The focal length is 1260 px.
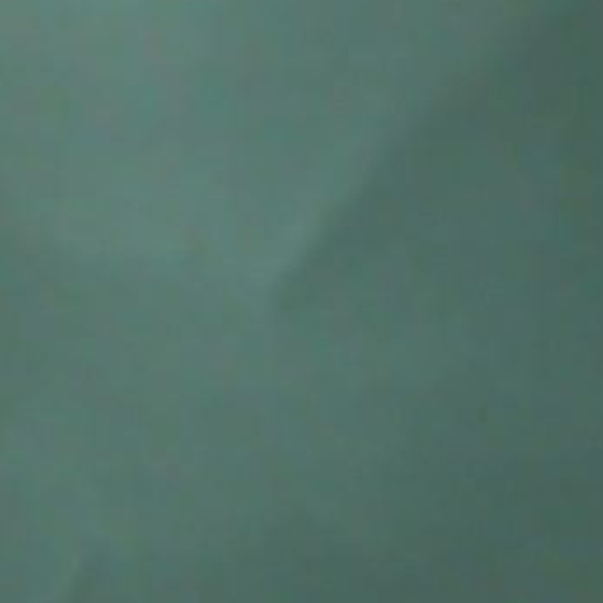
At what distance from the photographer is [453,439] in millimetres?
69

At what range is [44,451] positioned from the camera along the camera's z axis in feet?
0.229

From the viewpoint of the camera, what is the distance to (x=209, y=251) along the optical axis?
65mm

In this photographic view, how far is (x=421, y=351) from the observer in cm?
6.7

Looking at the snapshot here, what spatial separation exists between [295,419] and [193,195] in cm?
1.3

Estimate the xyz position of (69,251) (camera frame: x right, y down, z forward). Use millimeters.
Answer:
(-12, -3, 66)

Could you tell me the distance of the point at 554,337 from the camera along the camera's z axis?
0.067m

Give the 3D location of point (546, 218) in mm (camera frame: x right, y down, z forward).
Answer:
(12, -4, 65)

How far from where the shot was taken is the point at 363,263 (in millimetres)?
66

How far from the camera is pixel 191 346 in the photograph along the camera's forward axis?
6.7 centimetres

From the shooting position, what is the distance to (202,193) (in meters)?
0.065

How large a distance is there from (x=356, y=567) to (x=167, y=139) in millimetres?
27

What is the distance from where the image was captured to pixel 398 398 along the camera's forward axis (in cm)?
6.8

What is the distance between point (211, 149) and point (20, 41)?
0.42 inches

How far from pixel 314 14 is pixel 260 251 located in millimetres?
12

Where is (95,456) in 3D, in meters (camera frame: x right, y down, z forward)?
(-0.012, 0.009, 0.070)
